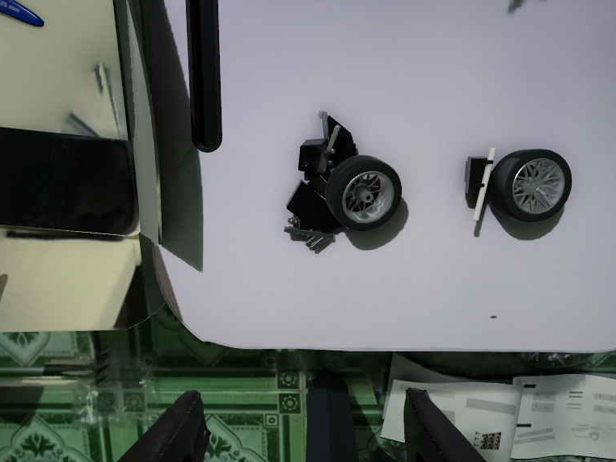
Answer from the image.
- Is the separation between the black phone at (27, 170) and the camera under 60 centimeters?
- Yes.
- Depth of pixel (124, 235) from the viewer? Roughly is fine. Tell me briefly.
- It's roughly 29 centimeters from the lens.
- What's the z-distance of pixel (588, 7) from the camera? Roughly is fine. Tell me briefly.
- Estimated at 23 centimeters.
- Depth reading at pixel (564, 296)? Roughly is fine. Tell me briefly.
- About 27 centimeters.
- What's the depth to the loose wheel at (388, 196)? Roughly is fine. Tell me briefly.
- The depth is 23 centimeters.
